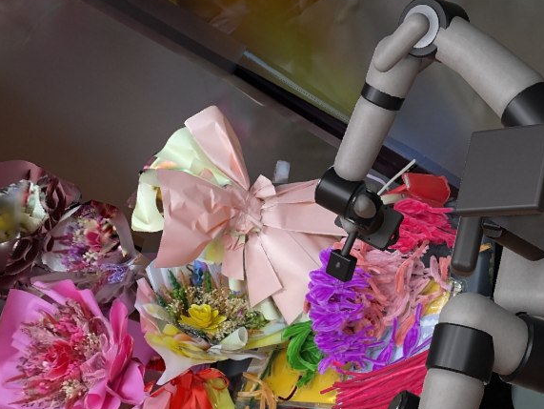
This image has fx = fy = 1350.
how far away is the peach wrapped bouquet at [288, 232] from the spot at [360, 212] 78 cm
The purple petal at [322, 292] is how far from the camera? 264 cm
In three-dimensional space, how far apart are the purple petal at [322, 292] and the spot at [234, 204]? 28 cm
